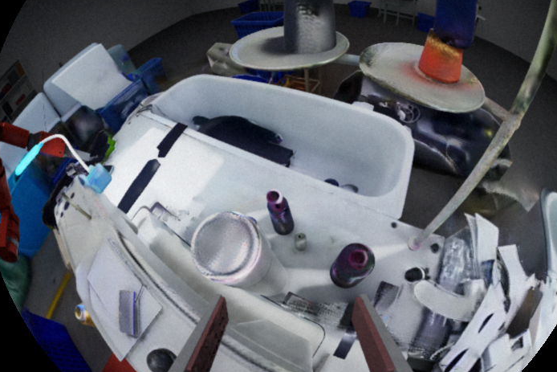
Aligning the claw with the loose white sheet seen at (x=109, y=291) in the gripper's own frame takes 156 mm left and 26 mm down.
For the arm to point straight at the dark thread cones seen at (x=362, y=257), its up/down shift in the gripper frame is 35 mm down.
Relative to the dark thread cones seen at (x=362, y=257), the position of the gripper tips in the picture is lower.
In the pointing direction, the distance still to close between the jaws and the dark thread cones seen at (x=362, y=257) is 129 mm.
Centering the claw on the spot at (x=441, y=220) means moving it 201 mm right and 2 mm up.
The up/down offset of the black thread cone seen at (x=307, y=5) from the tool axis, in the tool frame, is 204 mm up.
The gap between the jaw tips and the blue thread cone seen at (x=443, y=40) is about 201 mm.
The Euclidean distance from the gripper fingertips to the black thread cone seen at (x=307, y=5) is 208 mm.
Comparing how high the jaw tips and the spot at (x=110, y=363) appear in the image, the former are higher.
